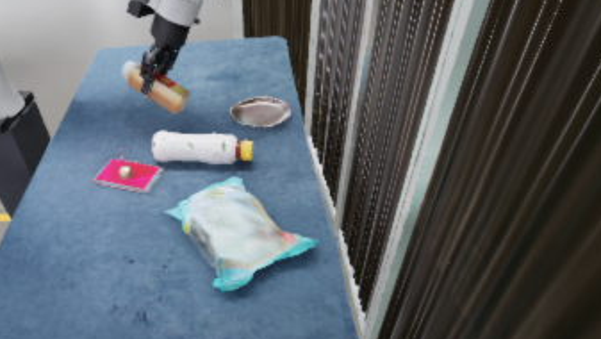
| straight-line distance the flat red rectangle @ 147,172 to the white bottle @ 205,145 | 0.135 m |
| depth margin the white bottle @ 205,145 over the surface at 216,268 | 0.205 m |
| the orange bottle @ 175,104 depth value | 0.954 m |
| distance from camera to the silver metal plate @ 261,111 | 1.087 m |
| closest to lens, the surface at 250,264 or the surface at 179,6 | the surface at 250,264 |
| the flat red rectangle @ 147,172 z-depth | 0.880 m |
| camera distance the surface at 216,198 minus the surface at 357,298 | -0.600 m |
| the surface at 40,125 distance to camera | 1.132 m |
